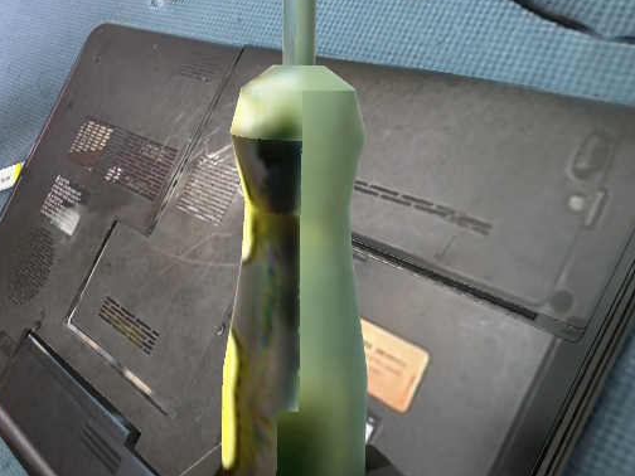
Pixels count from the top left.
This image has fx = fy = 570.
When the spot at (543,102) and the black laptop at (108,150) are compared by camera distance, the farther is the black laptop at (108,150).
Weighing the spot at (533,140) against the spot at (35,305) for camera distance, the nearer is the spot at (533,140).
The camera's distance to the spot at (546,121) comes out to 204mm.
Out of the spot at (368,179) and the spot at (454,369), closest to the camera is the spot at (454,369).
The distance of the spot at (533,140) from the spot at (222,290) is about 145mm.
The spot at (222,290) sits 260mm from the camera.
